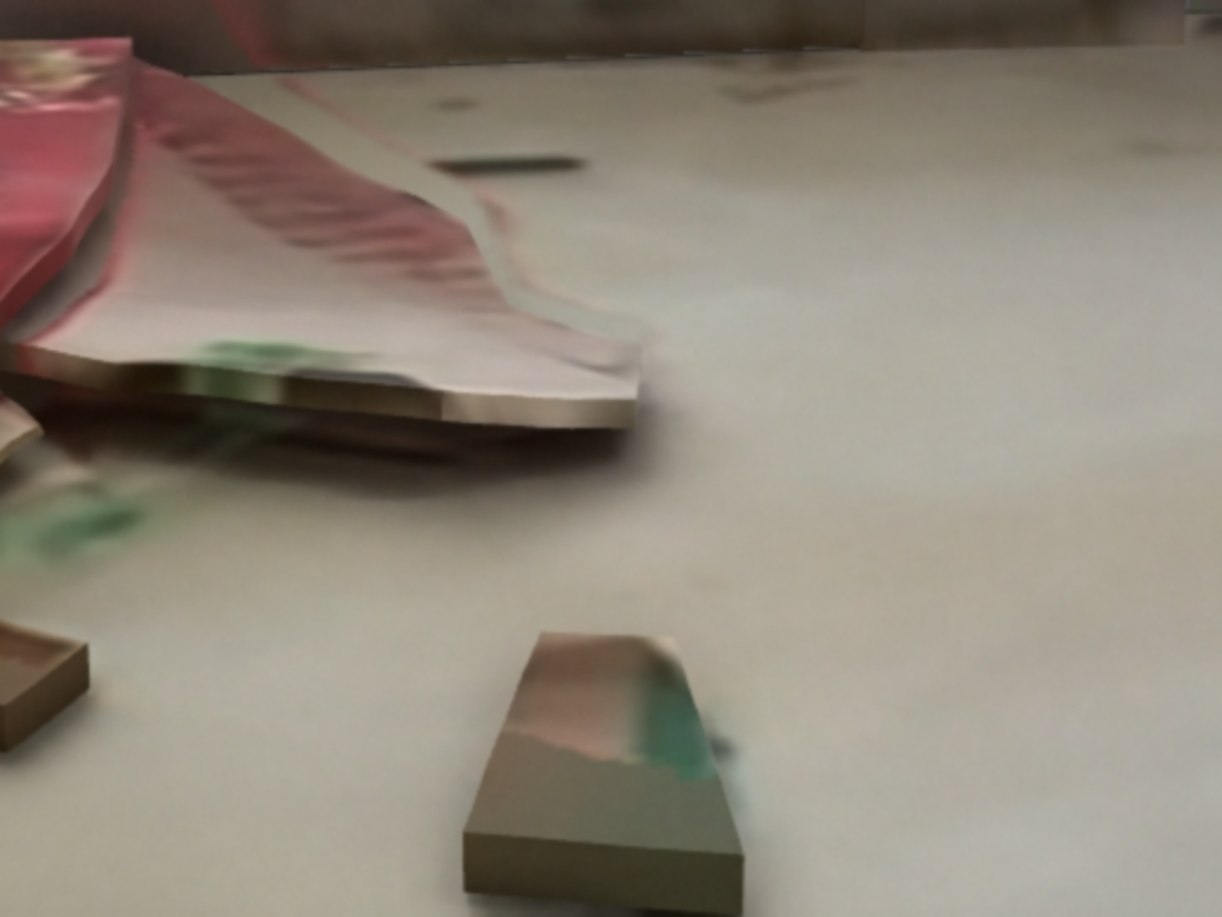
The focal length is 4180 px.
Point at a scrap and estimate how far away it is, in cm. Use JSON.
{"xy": [640, 795], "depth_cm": 33.4}
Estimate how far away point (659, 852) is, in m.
0.326
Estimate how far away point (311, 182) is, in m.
0.466
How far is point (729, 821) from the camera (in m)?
0.330
